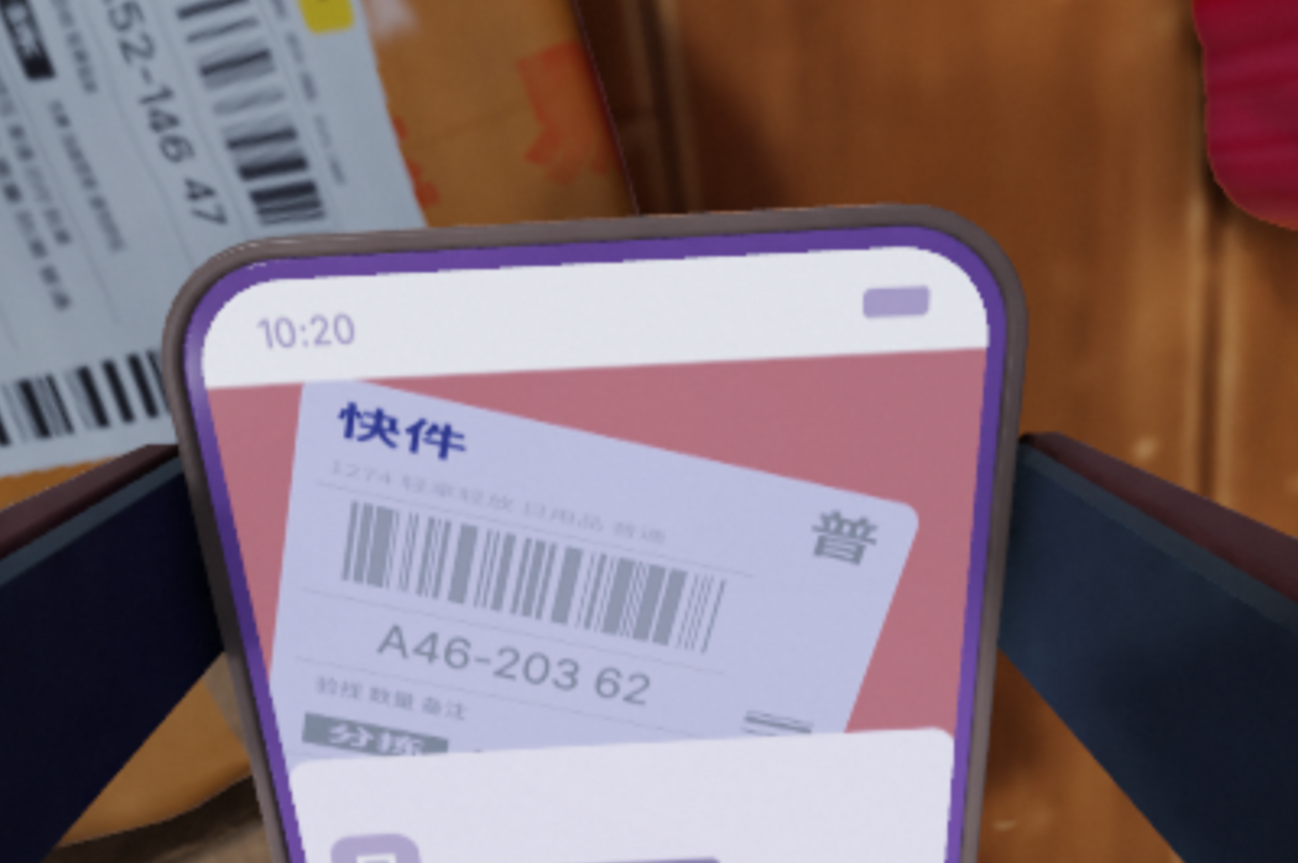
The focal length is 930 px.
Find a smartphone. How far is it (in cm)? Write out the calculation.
Position in the image: (475, 682)
Endpoints: (250, 765), (985, 765)
Span in the image = 985 − 250 = 735 px
Actual span ≈ 7.8 cm
Depth = focal length × actual span ÷ span in the image = 930 × 7.8 ÷ 735 = 9.9 cm
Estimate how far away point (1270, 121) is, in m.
0.224
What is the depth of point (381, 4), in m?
0.126
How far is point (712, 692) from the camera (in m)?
0.096
